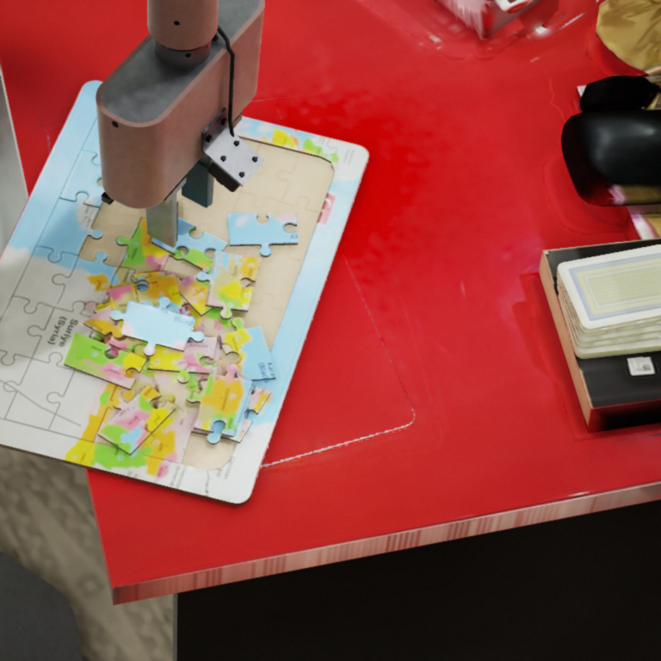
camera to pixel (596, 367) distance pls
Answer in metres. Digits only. 1.32
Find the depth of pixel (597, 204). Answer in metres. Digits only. 1.42
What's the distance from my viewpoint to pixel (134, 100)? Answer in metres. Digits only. 1.21
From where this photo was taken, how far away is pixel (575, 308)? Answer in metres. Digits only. 1.33
